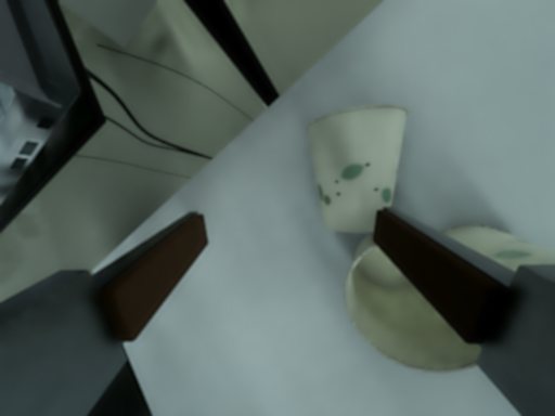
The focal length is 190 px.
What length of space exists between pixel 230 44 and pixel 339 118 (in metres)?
0.224

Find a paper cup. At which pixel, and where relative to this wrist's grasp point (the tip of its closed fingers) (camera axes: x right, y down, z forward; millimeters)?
[346, 172], offset (43, -33, 47)

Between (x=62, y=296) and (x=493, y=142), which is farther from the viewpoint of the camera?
(x=493, y=142)

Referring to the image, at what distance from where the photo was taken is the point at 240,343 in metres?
0.235

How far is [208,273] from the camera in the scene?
24.8cm

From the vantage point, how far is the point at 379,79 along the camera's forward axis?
176 mm

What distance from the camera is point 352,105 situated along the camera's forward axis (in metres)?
0.184

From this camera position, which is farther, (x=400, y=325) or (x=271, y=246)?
(x=271, y=246)

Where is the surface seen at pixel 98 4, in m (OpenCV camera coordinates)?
(-1.067, -1.209, 1.118)

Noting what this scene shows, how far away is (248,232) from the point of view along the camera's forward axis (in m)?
0.226

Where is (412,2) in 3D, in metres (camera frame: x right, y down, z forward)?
(0.119, -0.181, 0.166)

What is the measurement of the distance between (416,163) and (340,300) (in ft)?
0.492

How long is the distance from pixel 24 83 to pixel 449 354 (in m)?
0.229

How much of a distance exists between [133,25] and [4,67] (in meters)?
1.910

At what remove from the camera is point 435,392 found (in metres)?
0.168

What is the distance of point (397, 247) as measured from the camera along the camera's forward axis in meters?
0.065

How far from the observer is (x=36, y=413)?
0.094 ft
